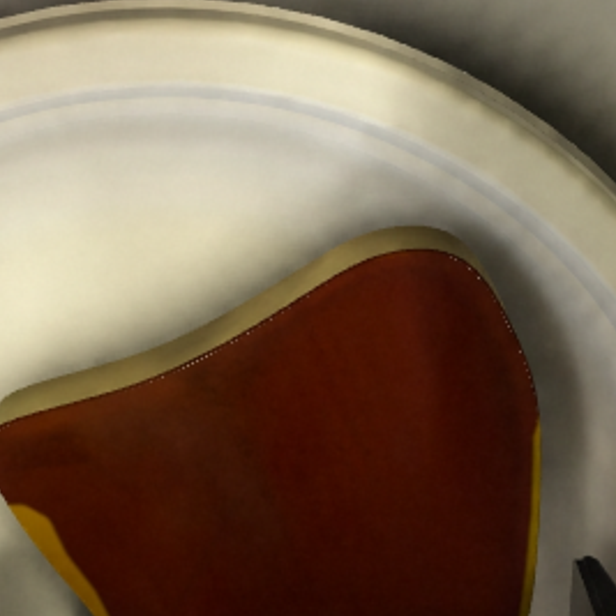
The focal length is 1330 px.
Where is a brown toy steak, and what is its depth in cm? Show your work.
Pixel: (213, 508)
Endpoints: (87, 608), (537, 405)
Apparent size = √((537 − 87)² + (608 − 405)²) = 494 px
Physical size ≈ 6.0 cm
Distance from the camera = focal length × physical size ÷ apparent size = 1330 × 6.0 ÷ 494 = 16.2 cm
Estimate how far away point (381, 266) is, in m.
0.152
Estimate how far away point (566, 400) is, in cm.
17.1
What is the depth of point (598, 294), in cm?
15.8
